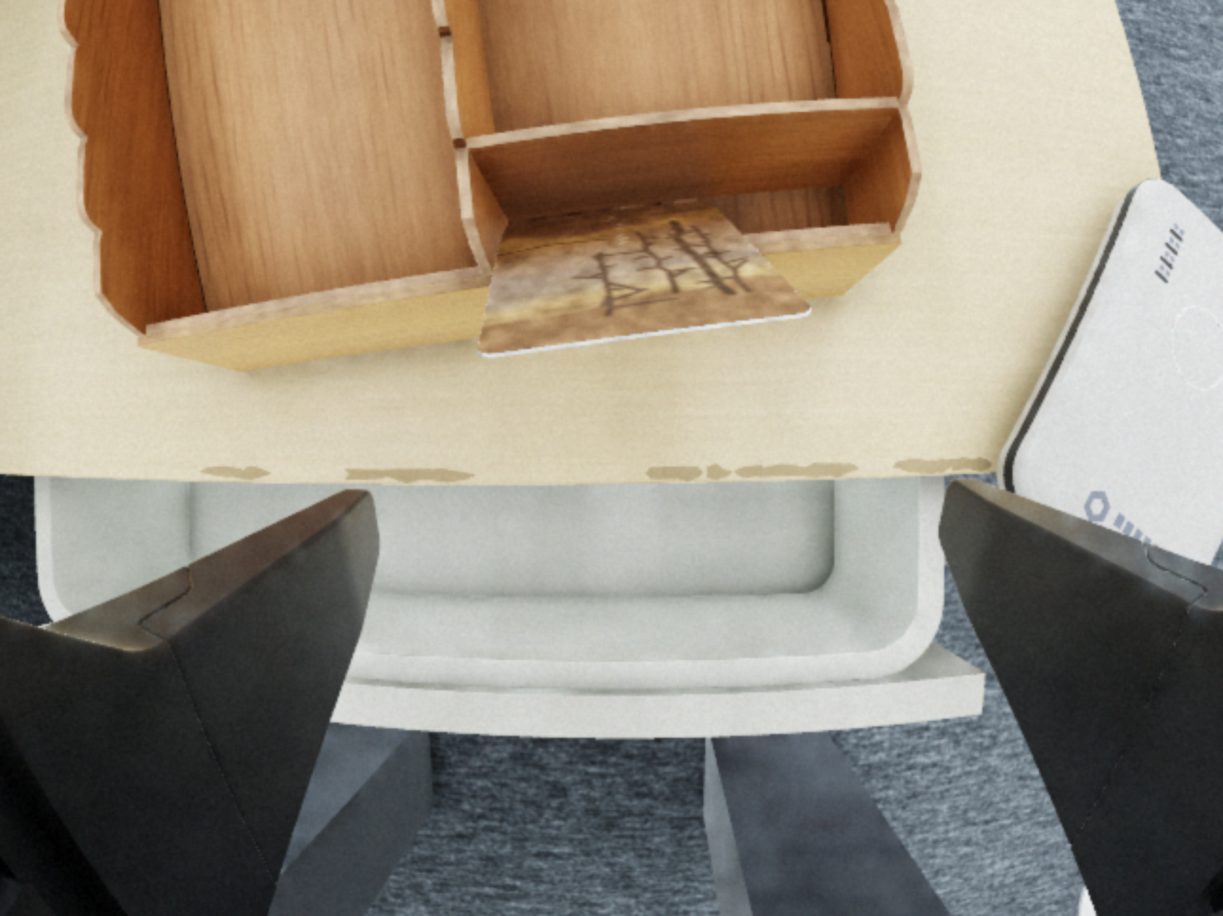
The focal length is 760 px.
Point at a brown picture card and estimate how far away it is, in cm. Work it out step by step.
Location: (620, 279)
Edge pixels: (489, 292), (763, 256)
Span in pixels = √((763 − 489)² + (292 − 256)²) = 276 px
Actual span ≈ 5.4 cm
Depth = focal length × actual span / span in pixels = 760 × 5.4 / 276 = 14.9 cm
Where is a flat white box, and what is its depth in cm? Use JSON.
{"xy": [1159, 308], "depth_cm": 18.7}
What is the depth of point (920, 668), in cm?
23.6
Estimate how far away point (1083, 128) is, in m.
0.21
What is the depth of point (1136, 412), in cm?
18.5
